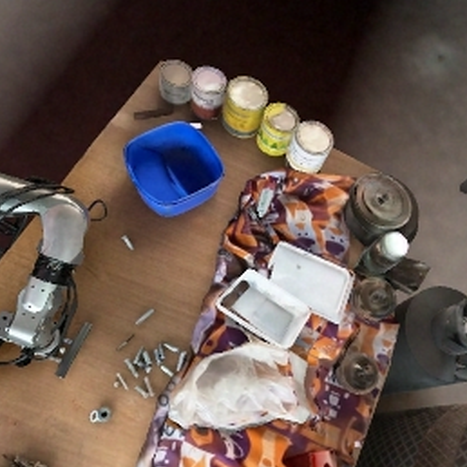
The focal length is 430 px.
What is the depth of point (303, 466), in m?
0.92
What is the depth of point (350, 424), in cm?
100.0
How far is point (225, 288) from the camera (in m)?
1.00
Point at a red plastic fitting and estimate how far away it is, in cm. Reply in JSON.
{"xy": [326, 464], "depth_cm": 89.9}
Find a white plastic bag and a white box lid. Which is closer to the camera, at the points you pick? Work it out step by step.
White plastic bag: pixel (265, 382), depth ≈ 94.1 cm
White box lid: pixel (312, 272), depth ≈ 109.4 cm
Depths: 94.1 < 109.4
Closer to the camera: white plastic bag
